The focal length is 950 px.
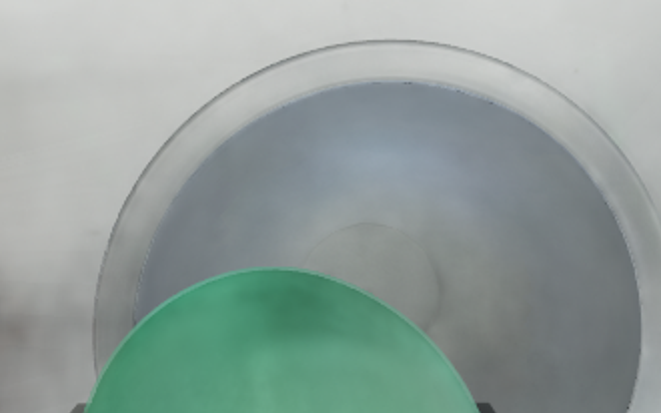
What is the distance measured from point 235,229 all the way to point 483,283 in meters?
0.087

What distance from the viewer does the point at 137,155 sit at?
259mm

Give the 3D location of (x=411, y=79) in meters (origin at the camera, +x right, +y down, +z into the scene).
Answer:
(0.022, -0.035, 0.259)

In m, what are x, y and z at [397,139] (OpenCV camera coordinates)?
(0.021, -0.022, 0.305)

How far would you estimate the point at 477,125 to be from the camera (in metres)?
0.289

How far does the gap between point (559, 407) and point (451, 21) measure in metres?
0.128

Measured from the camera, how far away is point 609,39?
0.263 metres

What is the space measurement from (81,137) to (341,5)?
79 millimetres

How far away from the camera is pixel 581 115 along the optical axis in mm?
263

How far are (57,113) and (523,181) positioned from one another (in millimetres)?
143

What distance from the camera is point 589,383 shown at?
295 millimetres

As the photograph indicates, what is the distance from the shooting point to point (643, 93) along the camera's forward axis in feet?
0.870

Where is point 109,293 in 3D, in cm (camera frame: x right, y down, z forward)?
(-6.1, 2.4, 26.0)

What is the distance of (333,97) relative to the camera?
0.905 ft

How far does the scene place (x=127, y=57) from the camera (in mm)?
256

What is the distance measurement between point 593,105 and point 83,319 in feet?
0.503

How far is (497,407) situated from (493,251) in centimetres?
5.2

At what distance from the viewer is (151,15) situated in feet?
0.836
